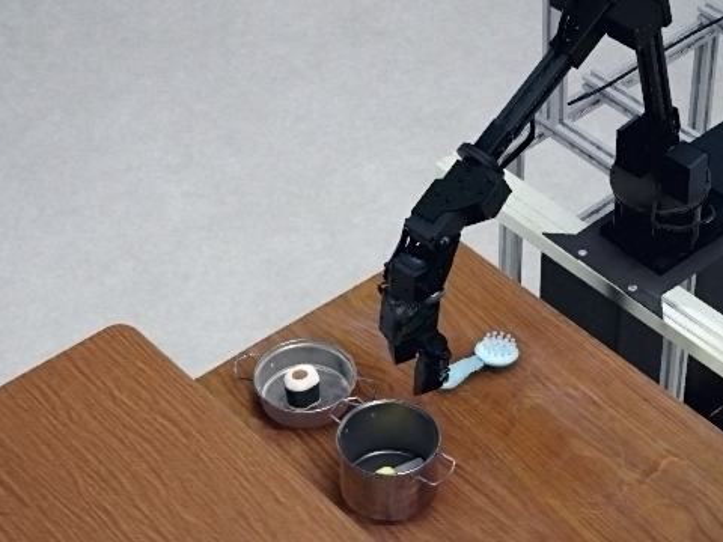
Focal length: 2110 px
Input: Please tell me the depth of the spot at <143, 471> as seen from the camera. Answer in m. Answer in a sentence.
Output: The spot at <143, 471> is at a depth of 1.82 m.
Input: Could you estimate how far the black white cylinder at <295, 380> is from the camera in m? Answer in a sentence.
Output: In camera coordinates, the black white cylinder at <295, 380> has a depth of 2.02 m.
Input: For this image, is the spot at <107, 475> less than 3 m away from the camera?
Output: yep
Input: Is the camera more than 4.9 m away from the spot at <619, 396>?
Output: nope
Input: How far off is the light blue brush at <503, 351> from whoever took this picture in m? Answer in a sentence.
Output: The scene depth at the light blue brush at <503, 351> is 2.07 m.
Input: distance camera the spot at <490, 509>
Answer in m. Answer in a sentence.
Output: The spot at <490, 509> sits 1.95 m from the camera.
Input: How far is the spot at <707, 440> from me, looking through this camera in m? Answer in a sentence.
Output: The distance from the camera to the spot at <707, 440> is 2.00 m.
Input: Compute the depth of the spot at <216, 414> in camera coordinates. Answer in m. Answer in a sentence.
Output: From the viewpoint of this photo, the spot at <216, 414> is 1.87 m away.
